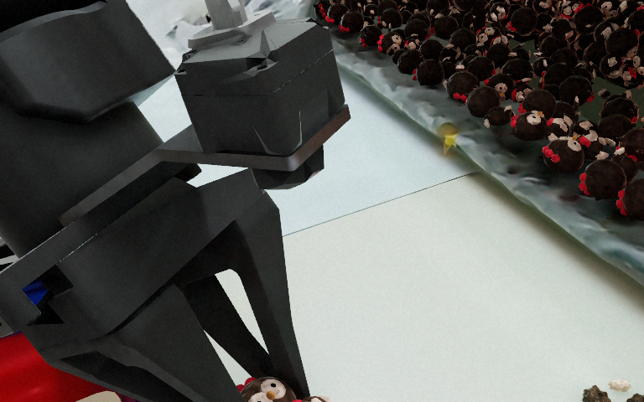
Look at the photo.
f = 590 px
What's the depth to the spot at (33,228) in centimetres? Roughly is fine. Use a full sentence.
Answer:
Along the camera's viewing axis, the spot at (33,228) is 16 centimeters out.
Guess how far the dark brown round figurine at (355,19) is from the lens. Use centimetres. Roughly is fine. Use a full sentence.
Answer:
The dark brown round figurine at (355,19) appears at a camera distance of 55 centimeters.
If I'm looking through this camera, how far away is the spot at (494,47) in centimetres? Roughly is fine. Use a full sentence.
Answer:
The estimated depth of the spot at (494,47) from the camera is 48 centimeters.
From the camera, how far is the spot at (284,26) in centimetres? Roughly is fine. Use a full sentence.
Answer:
The estimated depth of the spot at (284,26) from the camera is 12 centimeters.
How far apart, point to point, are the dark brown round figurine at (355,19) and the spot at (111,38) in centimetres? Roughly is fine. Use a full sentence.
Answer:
The Euclidean distance from the dark brown round figurine at (355,19) to the spot at (111,38) measures 40 centimeters.
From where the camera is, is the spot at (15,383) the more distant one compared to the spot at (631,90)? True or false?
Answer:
True.
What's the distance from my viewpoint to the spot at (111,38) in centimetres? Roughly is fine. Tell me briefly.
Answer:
The spot at (111,38) sits 18 centimeters from the camera.
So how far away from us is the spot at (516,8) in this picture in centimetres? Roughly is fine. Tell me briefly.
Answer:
The depth at the spot at (516,8) is 51 centimeters.
